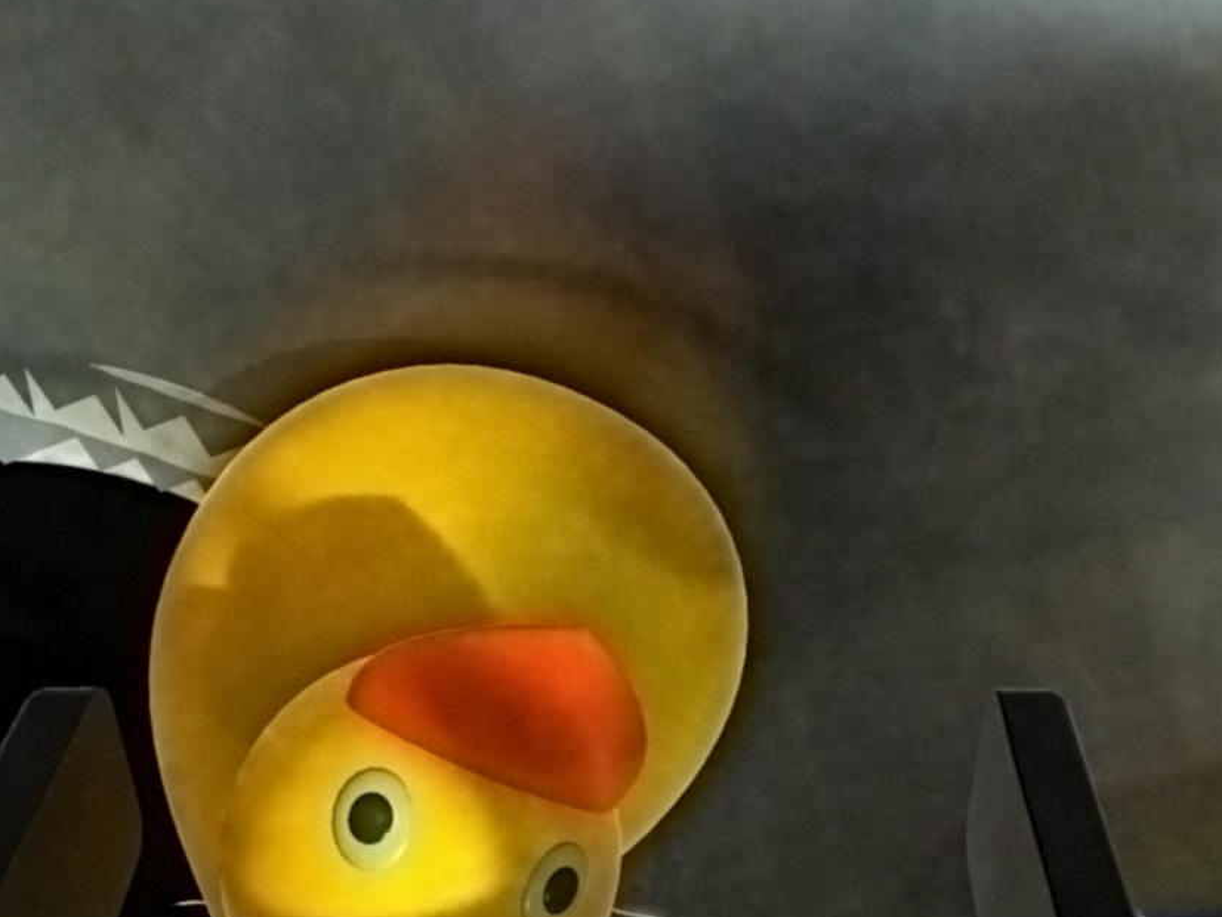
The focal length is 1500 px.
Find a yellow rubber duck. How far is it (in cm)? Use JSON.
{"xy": [472, 681], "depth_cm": 11.9}
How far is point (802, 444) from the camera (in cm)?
16.9
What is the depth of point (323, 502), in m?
0.146
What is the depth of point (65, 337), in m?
0.161
